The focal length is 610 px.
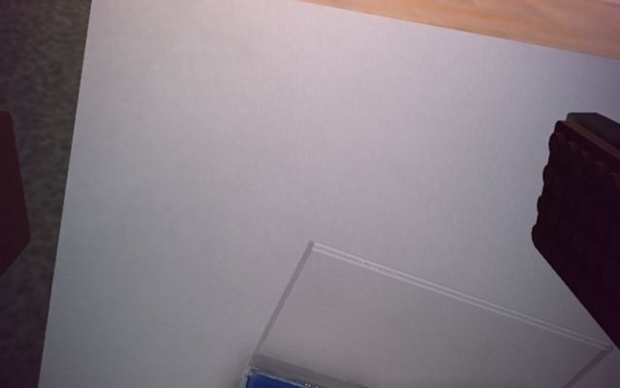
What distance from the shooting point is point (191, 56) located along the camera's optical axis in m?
0.37

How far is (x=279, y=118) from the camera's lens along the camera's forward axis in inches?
14.58

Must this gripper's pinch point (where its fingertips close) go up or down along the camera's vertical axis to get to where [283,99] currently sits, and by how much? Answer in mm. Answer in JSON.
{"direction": "up", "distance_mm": 52}

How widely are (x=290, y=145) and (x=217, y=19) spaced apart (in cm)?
9.9

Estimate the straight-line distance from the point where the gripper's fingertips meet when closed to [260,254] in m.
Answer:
0.23

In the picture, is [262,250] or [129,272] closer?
[129,272]

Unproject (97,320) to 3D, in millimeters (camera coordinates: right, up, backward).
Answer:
(-100, -60, -286)

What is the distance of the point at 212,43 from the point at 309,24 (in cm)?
7.2

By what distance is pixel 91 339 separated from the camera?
28.2 cm

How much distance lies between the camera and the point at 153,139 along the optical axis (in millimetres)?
338

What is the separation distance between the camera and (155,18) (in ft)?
1.23

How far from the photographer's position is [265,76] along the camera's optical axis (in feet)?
1.25

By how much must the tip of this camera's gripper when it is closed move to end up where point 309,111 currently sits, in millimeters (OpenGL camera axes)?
(4, 45, -279)

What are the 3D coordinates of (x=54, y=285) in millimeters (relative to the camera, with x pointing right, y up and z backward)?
(-121, -43, -288)

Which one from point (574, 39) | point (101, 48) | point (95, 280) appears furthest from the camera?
point (574, 39)

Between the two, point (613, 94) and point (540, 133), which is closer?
point (540, 133)

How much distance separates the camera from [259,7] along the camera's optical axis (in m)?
0.41

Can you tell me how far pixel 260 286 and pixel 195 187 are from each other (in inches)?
2.57

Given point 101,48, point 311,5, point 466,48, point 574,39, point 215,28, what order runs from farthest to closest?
point 574,39 > point 466,48 > point 311,5 > point 215,28 > point 101,48

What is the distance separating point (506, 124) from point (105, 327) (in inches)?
11.62

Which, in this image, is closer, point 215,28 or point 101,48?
point 101,48

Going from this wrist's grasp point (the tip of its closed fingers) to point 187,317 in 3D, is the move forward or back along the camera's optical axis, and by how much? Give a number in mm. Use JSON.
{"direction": "forward", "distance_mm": 199}

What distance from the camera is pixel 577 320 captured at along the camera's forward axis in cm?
36.9

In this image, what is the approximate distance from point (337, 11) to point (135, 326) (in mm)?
257

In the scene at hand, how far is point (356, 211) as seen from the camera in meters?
0.36

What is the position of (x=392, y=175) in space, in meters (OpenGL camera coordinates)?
(0.051, 0.012, -0.377)

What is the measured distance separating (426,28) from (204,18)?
16.4 centimetres
